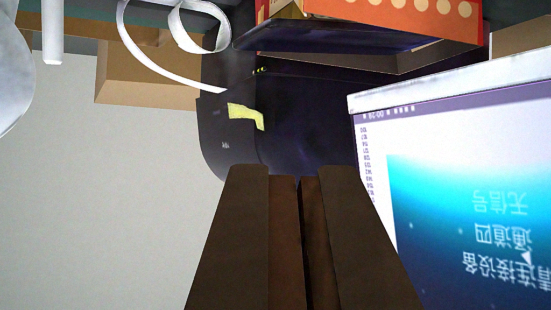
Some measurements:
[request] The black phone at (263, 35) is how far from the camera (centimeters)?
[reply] 40.1 cm
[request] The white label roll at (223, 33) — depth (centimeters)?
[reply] 60.5 cm
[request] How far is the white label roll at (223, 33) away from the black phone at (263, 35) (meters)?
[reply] 0.215 m
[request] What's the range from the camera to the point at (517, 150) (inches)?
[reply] 11.5 in
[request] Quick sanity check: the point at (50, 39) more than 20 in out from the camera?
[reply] no
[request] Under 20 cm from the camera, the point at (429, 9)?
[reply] no
